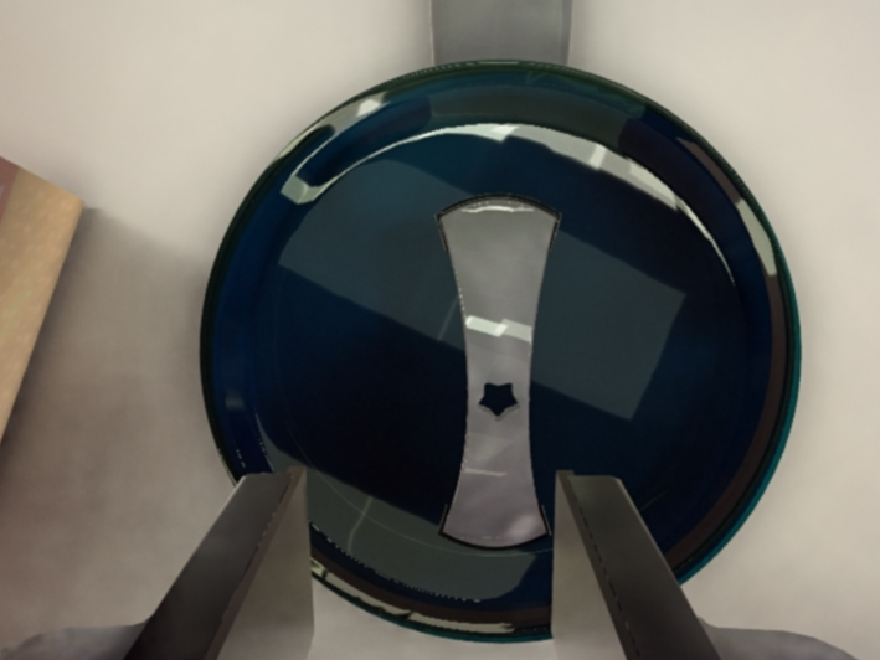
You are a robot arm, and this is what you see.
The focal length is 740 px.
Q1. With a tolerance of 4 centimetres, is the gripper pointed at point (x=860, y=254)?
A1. no

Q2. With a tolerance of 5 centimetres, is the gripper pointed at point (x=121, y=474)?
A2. no

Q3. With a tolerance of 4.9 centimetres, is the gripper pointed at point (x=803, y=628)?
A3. no

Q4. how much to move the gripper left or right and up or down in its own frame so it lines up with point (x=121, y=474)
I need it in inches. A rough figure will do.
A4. Go 3 inches to the left and 1 inch down.

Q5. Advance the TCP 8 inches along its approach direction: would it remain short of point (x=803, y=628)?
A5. no

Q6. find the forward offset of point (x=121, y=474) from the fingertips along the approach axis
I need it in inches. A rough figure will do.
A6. 3 inches.

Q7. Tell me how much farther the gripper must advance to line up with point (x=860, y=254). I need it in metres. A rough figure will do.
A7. Something like 0.08 metres.

